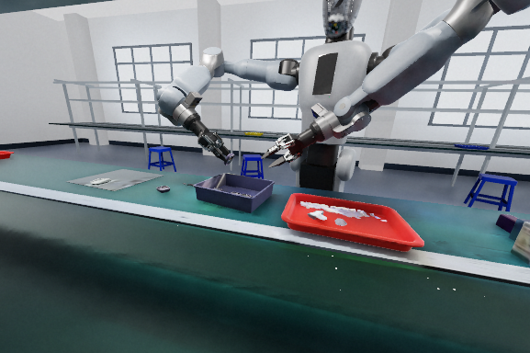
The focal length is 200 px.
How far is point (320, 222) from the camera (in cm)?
56.0
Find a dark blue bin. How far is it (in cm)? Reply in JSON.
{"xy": [206, 190], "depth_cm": 65.4}
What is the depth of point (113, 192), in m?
0.726
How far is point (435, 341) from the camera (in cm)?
26.8
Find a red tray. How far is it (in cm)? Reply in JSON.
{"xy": [399, 241], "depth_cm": 42.2}
